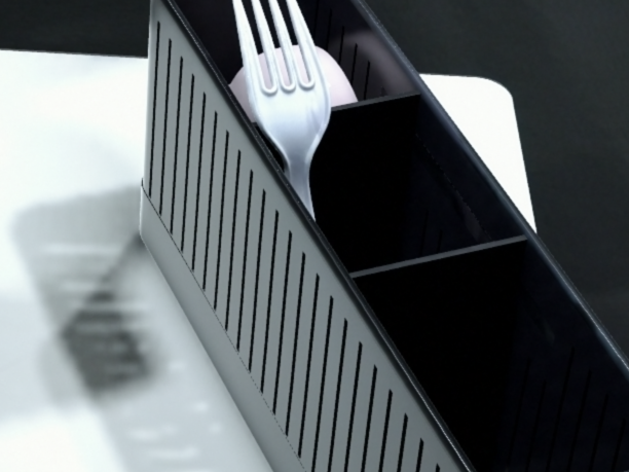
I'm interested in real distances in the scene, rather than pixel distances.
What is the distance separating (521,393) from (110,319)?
163 mm

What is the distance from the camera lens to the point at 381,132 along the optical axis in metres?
0.782

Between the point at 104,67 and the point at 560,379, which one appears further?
the point at 104,67

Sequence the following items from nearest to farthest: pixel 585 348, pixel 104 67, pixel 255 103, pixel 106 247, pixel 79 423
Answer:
pixel 585 348 < pixel 255 103 < pixel 79 423 < pixel 106 247 < pixel 104 67

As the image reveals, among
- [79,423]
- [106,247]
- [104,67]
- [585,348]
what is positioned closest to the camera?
[585,348]

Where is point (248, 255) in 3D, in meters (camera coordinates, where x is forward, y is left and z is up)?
(0.782, 0.020, -0.006)

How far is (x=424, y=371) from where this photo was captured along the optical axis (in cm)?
74.9

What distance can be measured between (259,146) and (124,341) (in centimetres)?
12.1

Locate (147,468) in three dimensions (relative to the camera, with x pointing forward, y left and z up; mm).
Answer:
(800, 52, -73)

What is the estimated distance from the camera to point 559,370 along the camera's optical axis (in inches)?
28.62

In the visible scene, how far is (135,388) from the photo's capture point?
82.7 centimetres

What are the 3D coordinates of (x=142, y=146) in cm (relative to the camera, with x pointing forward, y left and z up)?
(92.5, 6.3, 3.3)

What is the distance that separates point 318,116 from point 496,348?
0.087 meters

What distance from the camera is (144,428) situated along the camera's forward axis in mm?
814

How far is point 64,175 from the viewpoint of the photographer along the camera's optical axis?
0.907 m

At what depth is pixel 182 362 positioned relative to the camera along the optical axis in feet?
2.754

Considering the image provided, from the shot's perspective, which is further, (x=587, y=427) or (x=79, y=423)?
(x=79, y=423)

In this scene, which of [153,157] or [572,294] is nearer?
[572,294]

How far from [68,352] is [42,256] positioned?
0.159 feet

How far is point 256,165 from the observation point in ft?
2.488

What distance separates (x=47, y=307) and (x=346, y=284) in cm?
17.6

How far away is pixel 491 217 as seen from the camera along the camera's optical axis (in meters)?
0.749

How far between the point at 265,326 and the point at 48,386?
0.279 ft
